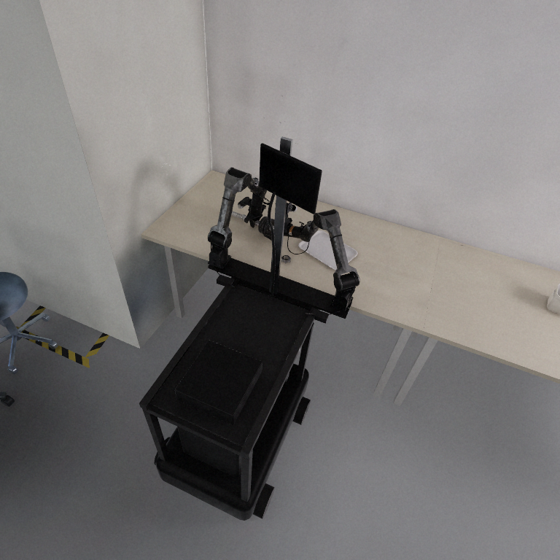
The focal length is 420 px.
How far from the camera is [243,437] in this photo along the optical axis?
1.420 metres

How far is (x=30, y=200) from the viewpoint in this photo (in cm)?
195.3

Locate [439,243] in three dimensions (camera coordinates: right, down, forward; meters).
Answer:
(0.857, -0.198, 2.241)

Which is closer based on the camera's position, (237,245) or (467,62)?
(467,62)

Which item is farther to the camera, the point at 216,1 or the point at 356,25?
the point at 216,1

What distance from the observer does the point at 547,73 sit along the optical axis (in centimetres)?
163.1

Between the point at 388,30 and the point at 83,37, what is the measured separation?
3.897 feet

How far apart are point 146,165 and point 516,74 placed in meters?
1.638

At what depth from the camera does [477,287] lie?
2024mm

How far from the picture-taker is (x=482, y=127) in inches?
72.78

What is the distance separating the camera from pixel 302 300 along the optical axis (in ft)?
6.054

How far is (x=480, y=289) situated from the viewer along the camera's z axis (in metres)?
2.018

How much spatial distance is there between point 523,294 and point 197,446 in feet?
5.470

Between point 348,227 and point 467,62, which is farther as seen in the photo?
point 348,227

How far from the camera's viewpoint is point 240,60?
81.43 inches

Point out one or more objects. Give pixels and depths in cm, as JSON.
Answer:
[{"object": "stool", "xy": [11, 289], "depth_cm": 218.6}]

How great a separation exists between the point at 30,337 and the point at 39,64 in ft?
5.276

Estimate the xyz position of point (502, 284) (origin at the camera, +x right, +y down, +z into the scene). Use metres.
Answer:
(1.096, 0.023, 2.050)
